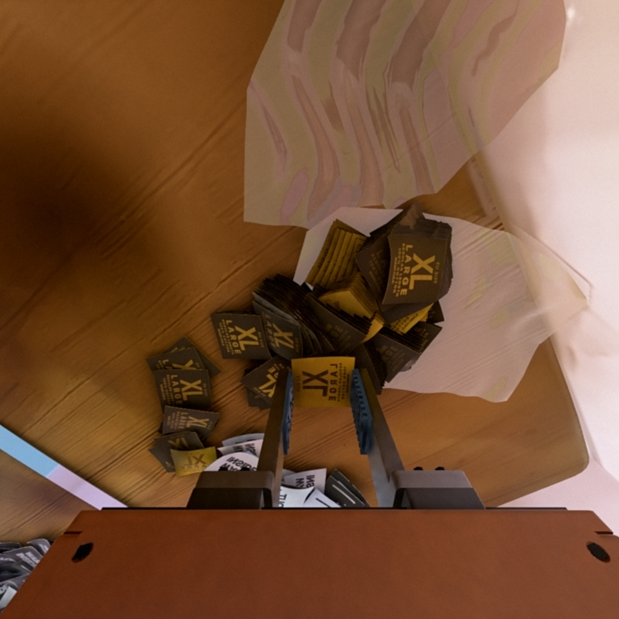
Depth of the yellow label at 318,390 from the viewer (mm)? 165 mm
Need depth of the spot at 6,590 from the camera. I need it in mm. 313 mm
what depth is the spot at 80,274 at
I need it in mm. 179 mm
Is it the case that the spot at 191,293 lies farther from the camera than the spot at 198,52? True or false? True
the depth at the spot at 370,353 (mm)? 175 mm
